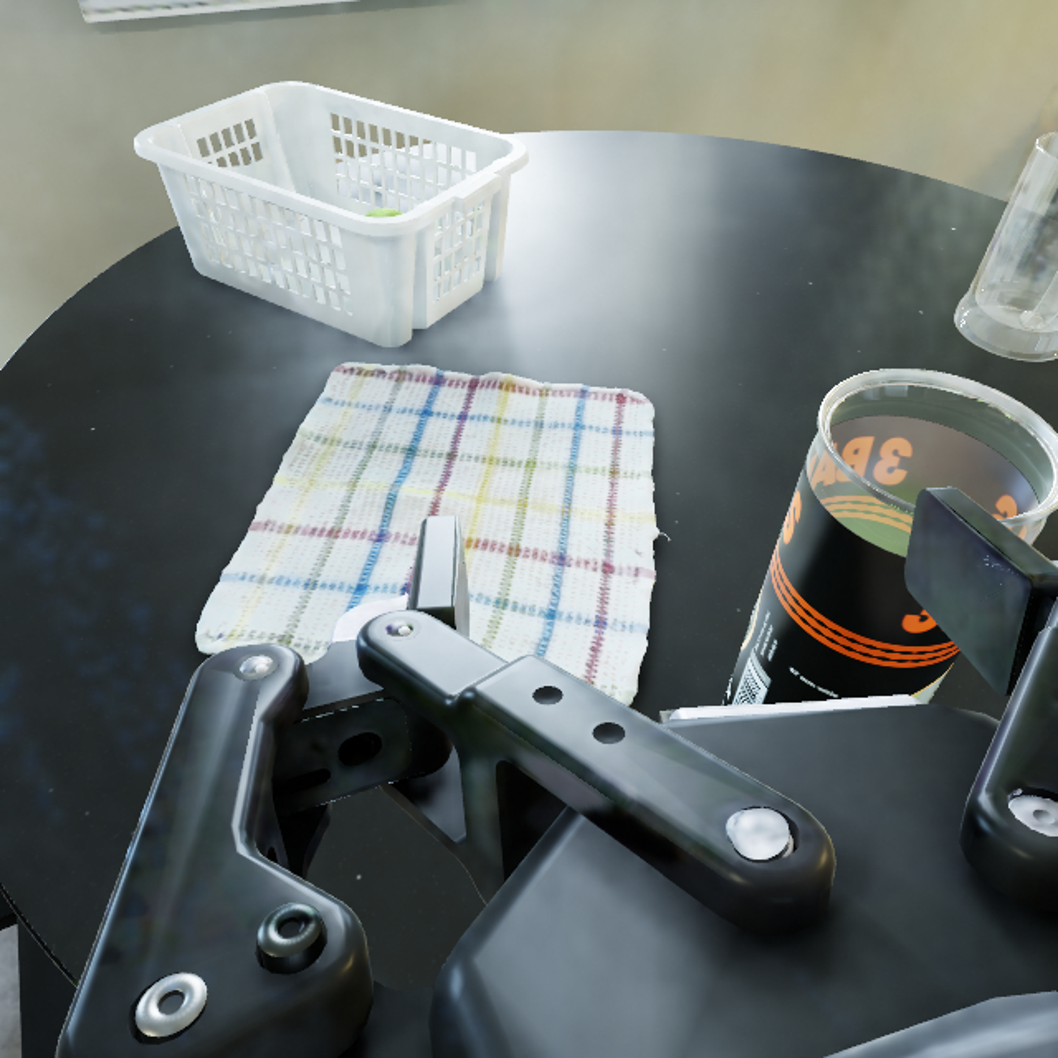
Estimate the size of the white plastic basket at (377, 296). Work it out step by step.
Real size ~ 29.0 cm
Edge pixels: (157, 164), (503, 256)
Size in pixels = sqrt((503 - 157)**2 + (256 - 164)**2) = 358 px
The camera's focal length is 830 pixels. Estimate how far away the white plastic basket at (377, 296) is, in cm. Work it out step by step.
Distance from the camera = focal length * real size / size in pixels = 830 * 29.0 / 358 = 67.2 cm
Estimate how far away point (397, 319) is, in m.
0.649
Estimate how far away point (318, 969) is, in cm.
6.7
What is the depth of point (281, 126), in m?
0.780
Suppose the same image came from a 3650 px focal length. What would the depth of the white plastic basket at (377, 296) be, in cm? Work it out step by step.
Distance from the camera = focal length * real size / size in pixels = 3650 * 29.0 / 358 = 295.7 cm
